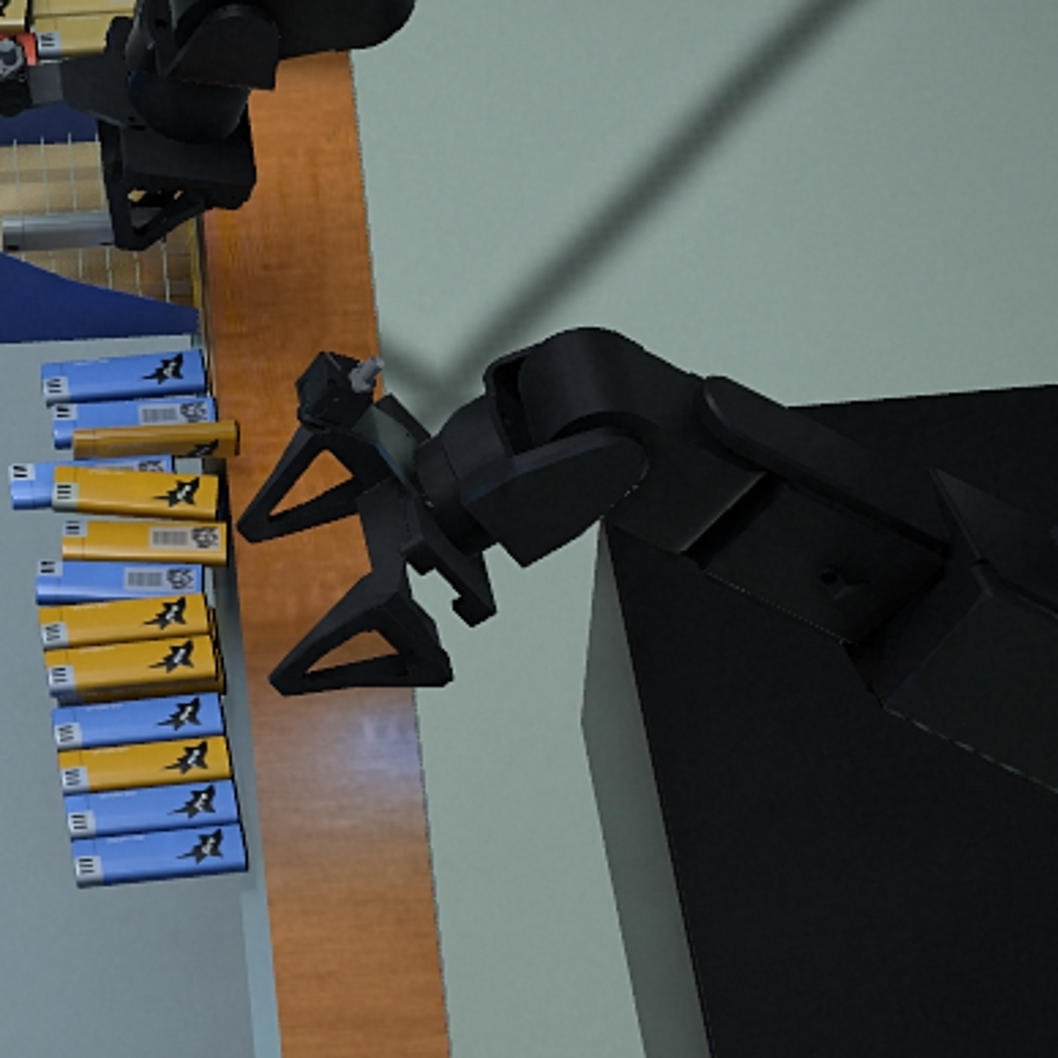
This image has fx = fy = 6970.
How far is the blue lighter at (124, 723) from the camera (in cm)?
328.2
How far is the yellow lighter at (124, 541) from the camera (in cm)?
337.9
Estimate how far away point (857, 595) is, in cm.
321.7
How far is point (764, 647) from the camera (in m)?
3.97
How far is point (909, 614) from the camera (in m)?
3.23
